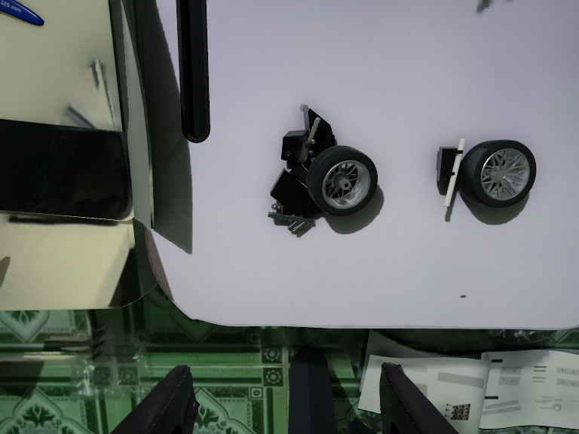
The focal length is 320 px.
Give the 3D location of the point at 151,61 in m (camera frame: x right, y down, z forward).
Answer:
(-0.105, -0.118, 0.246)

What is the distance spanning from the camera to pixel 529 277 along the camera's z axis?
26.5 cm

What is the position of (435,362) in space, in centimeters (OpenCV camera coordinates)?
(22.5, 22.4, 50.0)

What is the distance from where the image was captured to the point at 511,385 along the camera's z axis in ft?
1.75

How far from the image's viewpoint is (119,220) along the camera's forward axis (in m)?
0.29

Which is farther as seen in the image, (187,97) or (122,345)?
(122,345)

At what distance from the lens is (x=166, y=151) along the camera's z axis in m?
0.26

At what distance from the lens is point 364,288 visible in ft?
0.89

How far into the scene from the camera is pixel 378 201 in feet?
0.85

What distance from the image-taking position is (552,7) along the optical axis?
0.767 feet

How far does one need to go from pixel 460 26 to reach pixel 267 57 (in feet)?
0.47

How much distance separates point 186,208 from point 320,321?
0.15m

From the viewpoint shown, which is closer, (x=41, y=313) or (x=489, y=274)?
(x=489, y=274)

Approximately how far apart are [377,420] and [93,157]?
0.61 meters

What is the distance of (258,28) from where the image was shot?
0.24m

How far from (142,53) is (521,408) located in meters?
0.73
